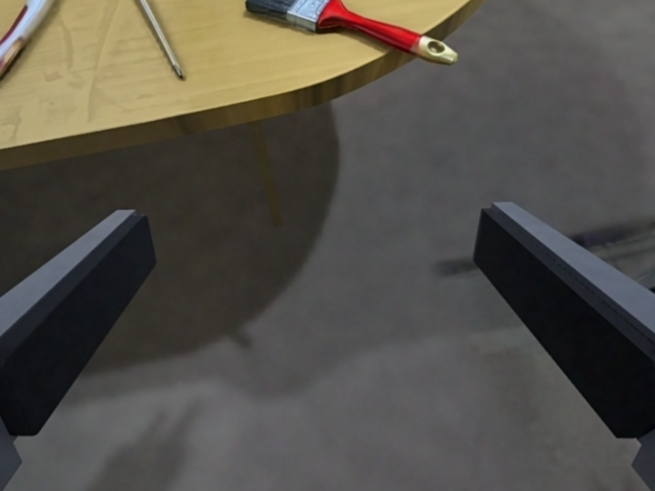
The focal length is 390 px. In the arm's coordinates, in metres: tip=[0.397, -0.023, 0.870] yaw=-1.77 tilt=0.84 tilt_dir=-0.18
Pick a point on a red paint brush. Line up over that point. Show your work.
Red paint brush: pixel (301, 8)
Going straight down, the gripper lands at: (319, 387)
Gap right in the image ≈ -0.007 m
Gap up in the image ≈ 0.275 m
Image right, in the arm's axes = (cos(yaw), sin(yaw)) = (cos(-1.77), sin(-1.77)) = (-0.198, -0.980)
Image up, in the arm's axes = (-sin(yaw), cos(yaw)) = (0.980, -0.198)
Move = gap right · image right + gap up · image up = -0.007 · (-0.198, -0.980) + 0.275 · (0.980, -0.198) = (0.271, -0.048) m
New position = tip + move = (0.397, -0.023) + (0.271, -0.048) = (0.668, -0.071) m
Distance to move = √(0.271² + (-0.048)²) = 0.275 m
Lined up already (within 0.02 m)? 0.275 ≥ 0.02, so no
